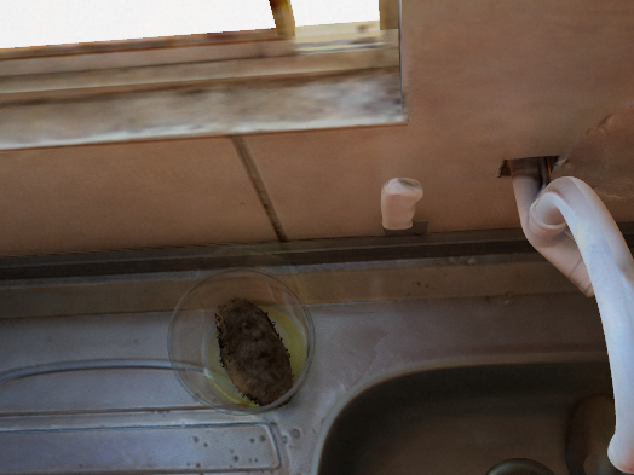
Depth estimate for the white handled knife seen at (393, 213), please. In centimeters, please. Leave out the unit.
67.2
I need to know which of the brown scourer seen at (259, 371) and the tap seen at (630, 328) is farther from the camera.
brown scourer
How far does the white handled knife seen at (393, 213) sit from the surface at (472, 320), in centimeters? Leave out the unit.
18.6
